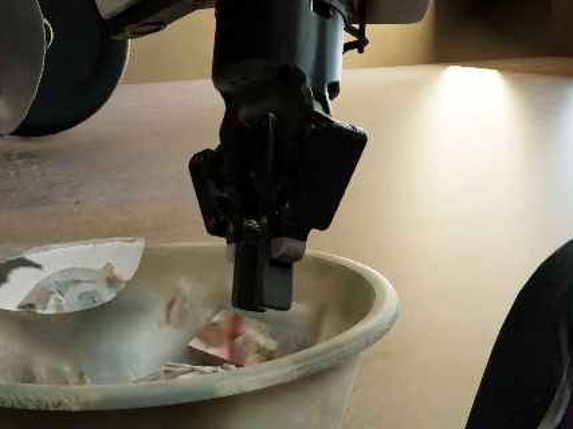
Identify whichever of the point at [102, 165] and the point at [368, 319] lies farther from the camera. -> point at [102, 165]
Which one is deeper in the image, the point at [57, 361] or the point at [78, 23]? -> point at [78, 23]
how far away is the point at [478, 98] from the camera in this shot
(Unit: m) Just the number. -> 2.29
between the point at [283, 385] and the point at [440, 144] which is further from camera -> point at [440, 144]
